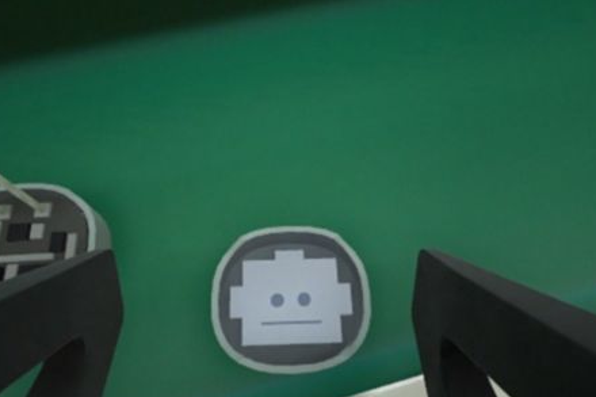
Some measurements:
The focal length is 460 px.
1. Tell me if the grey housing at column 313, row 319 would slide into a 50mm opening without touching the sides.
yes
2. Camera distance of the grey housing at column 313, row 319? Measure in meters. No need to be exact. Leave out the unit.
0.09
